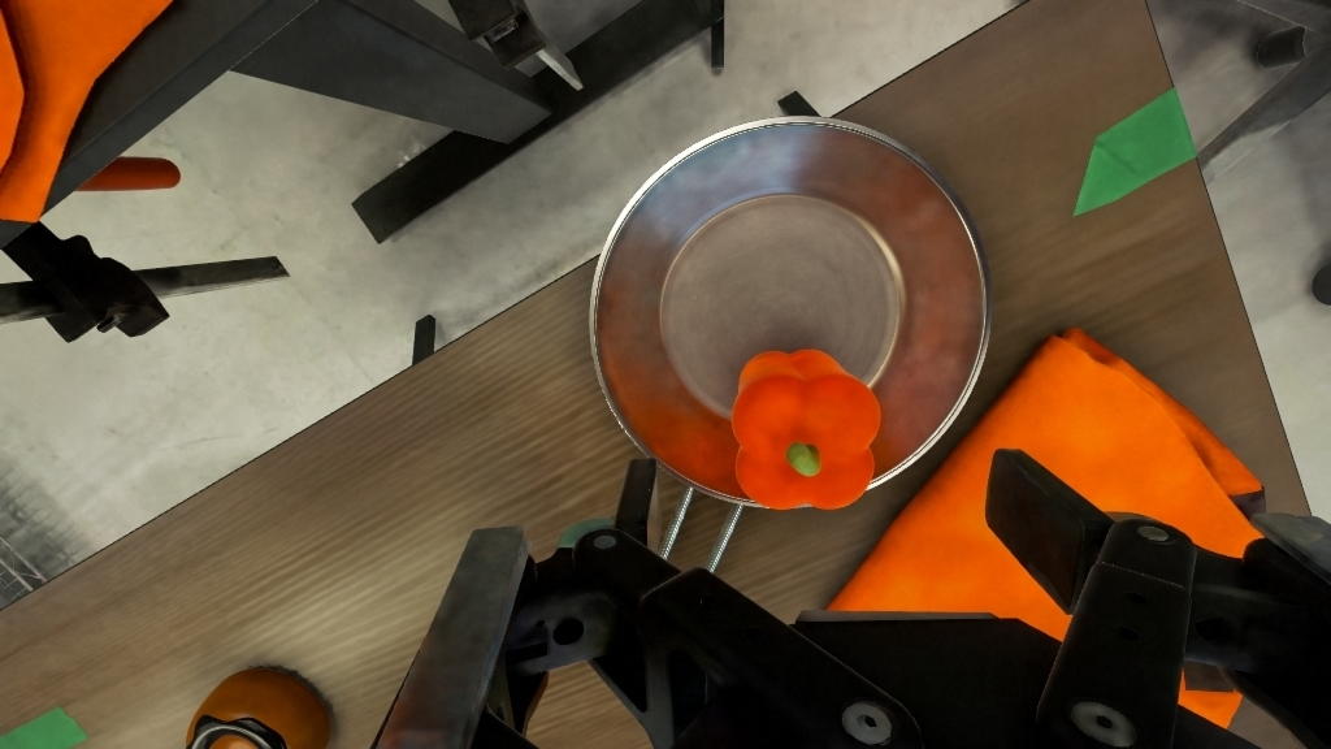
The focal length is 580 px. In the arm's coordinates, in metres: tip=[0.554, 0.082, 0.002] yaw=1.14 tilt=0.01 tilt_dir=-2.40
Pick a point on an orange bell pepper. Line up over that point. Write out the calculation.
Orange bell pepper: pixel (803, 420)
Where the gripper would land: (805, 452)
Gap right in the image ~ -0.001 m
Gap up in the image ~ 0.011 m
Image right, in the arm's axes = (cos(yaw), sin(yaw)) = (cos(1.14), sin(1.14)) = (0.418, 0.909)
Image up, in the arm's axes = (-sin(yaw), cos(yaw)) = (-0.909, 0.418)
Move = gap right * image right + gap up * image up = -0.001 * (0.418, 0.909) + 0.011 * (-0.909, 0.418) = (-0.010, 0.004) m
Goal = tip + move = (0.554, 0.082) + (-0.010, 0.004) = (0.544, 0.086) m
Length of the move = sqrt((-0.010)**2 + 0.004**2) = 0.011 m
Lined up before moving (within 0.02 m)? 0.011 < 0.02, so yes
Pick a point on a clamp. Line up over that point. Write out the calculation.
Clamp: pixel (95, 285)
Where the gripper would land: (805, 452)
Gap right in the image ~ -0.340 m
Gap up in the image ~ 0.048 m
Image right, in the arm's axes = (cos(yaw), sin(yaw)) = (cos(1.14), sin(1.14)) = (0.418, 0.909)
Image up, in the arm's axes = (-sin(yaw), cos(yaw)) = (-0.909, 0.418)
Move = gap right * image right + gap up * image up = -0.340 * (0.418, 0.909) + 0.048 * (-0.909, 0.418) = (-0.186, -0.289) m
Goal = tip + move = (0.554, 0.082) + (-0.186, -0.289) = (0.368, -0.207) m
Length of the move = sqrt((-0.186)**2 + (-0.289)**2) = 0.344 m
Lined up before moving (within 0.02 m)? 0.344 >= 0.02, so no
